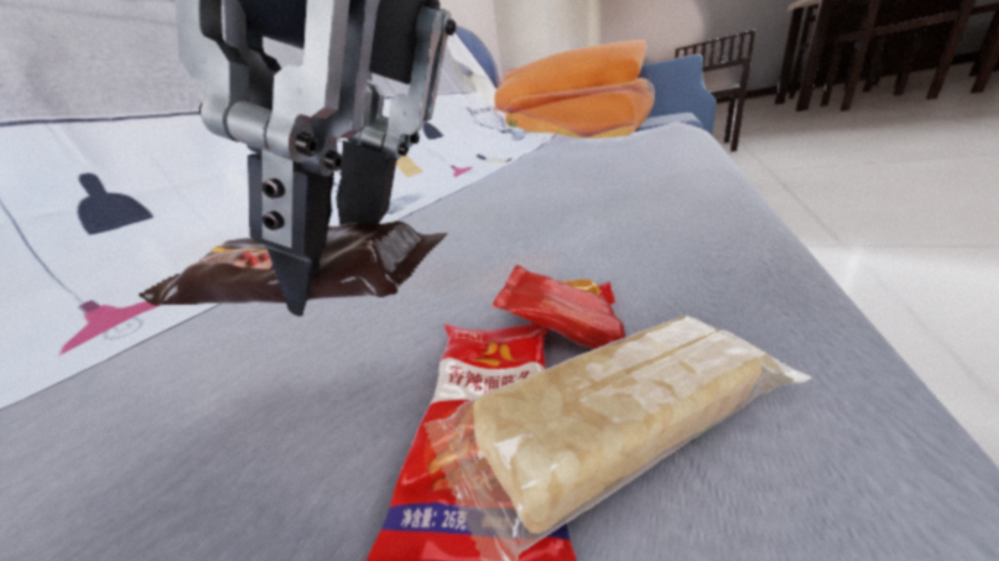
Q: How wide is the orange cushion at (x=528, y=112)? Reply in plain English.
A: That'd be about 5.8 in.
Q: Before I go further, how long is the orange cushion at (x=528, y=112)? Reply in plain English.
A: Estimated 17.1 in.
